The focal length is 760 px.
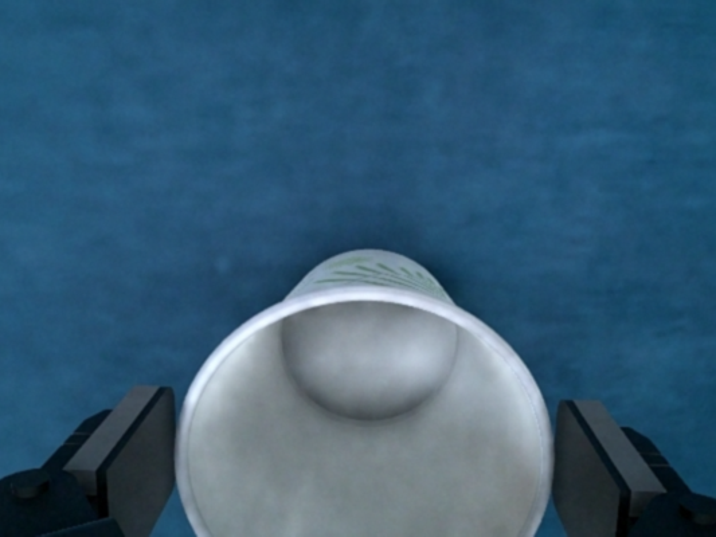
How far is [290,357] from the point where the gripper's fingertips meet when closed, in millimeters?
75

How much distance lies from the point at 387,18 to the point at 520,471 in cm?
12.3

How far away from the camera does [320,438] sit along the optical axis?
21.1 centimetres

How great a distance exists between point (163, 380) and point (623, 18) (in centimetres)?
16.7

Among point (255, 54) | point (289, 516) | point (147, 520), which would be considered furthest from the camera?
point (255, 54)

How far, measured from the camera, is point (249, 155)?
0.215 meters

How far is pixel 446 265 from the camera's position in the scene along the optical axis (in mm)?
221

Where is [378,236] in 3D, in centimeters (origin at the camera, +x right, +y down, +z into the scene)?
(0.6, -0.9, 22.0)

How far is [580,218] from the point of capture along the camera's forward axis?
217 mm

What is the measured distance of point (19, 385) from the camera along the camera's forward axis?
233 mm

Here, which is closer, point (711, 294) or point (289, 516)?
point (289, 516)

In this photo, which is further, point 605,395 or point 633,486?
point 605,395

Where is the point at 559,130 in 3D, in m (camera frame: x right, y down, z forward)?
(0.056, -0.038, 0.212)

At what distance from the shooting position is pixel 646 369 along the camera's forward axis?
226 mm

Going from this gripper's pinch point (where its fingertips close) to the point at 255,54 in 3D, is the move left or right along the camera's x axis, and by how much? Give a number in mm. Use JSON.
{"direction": "left", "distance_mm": 29}

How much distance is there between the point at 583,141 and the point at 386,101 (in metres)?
0.056

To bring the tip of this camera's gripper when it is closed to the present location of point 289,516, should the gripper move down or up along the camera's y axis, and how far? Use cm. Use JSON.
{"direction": "down", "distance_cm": 2.5}

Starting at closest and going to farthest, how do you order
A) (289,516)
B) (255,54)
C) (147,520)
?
(147,520) → (289,516) → (255,54)

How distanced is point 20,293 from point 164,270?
45 millimetres

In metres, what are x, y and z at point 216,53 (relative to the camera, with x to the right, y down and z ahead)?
(-0.039, -0.060, 0.209)

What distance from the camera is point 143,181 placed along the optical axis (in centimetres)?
21.8

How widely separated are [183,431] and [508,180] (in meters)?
0.118

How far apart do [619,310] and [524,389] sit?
9.4 cm

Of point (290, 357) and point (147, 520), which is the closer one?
point (147, 520)

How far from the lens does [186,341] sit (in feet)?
0.749

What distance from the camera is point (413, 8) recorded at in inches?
8.09

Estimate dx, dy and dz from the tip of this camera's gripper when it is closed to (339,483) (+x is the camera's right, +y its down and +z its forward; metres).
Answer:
(-0.006, 0.023, 0.045)
